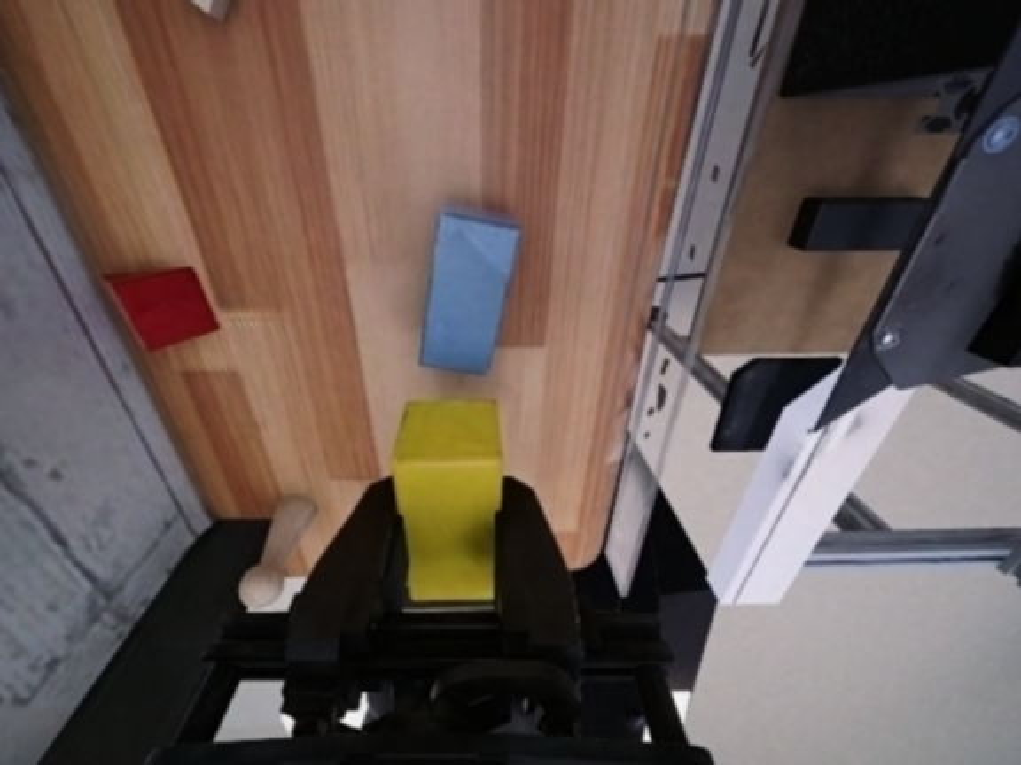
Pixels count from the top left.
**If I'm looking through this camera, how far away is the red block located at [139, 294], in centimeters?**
16.4 centimeters

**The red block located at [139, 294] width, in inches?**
1.3 inches

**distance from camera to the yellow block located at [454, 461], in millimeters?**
103 millimeters

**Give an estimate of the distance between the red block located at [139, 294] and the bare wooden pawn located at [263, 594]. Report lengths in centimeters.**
14.4 centimeters

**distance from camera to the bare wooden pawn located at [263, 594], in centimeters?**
19.6 centimeters

